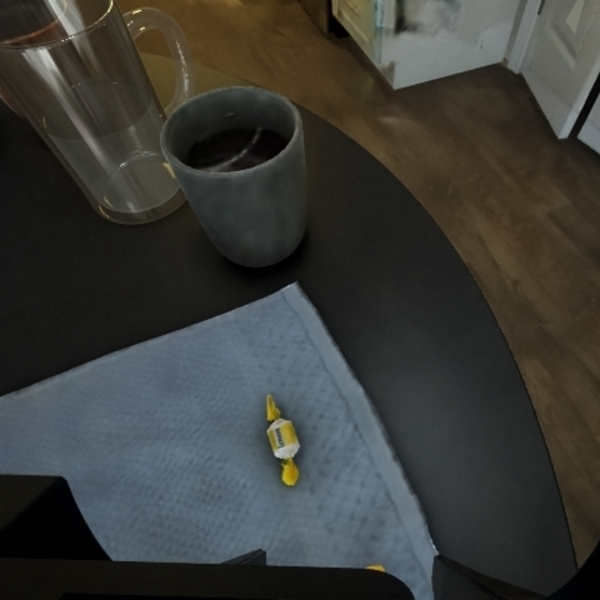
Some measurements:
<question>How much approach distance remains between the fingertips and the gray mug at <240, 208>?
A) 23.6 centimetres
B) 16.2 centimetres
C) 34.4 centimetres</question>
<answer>B) 16.2 centimetres</answer>
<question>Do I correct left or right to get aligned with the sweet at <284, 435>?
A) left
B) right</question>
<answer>A) left</answer>
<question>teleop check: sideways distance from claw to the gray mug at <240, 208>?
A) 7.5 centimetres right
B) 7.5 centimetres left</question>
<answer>B) 7.5 centimetres left</answer>
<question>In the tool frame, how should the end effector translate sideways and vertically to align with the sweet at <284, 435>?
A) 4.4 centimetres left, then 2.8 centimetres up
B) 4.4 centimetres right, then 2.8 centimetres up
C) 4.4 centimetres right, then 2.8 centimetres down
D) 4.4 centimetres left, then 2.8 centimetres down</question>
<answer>D) 4.4 centimetres left, then 2.8 centimetres down</answer>
